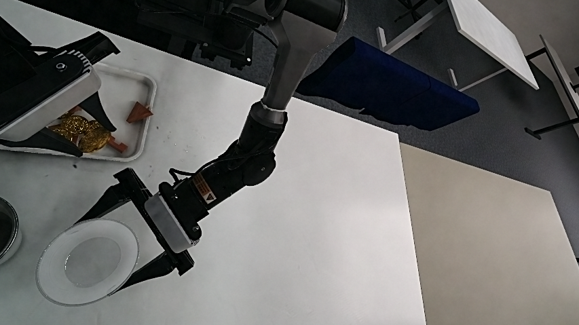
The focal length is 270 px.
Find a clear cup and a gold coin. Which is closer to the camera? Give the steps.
Clear cup: at (110, 256), depth ≈ 41.3 cm
Gold coin: at (98, 138), depth ≈ 31.3 cm
Comparison: 31.3 < 41.3
Closer to the camera: gold coin
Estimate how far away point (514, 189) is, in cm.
145.0
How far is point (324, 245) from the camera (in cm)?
64.4
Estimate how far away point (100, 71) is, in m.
0.497
